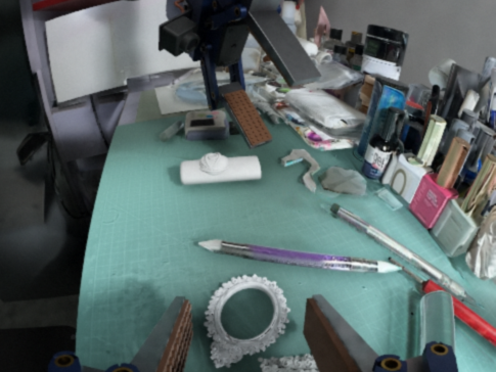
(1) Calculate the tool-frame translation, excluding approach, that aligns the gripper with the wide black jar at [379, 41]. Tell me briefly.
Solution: You'd move 0.171 m right and 0.235 m up.
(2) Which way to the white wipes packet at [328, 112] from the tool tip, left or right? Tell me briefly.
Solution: I'd say right.
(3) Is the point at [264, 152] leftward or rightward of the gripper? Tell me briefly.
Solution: That's right.
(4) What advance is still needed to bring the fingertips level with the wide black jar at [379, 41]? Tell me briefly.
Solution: Around 0.155 m forward.
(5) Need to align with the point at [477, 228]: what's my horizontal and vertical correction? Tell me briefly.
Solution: Slide 0.165 m right and 0.032 m up.
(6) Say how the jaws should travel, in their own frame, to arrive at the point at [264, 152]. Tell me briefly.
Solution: Shift 0.023 m right, 0.089 m up and 0.152 m forward.
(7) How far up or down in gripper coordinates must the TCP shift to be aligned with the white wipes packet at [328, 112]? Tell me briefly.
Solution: You'd move 0.136 m up.
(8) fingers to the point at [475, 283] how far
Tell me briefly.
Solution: Something like 0.170 m.
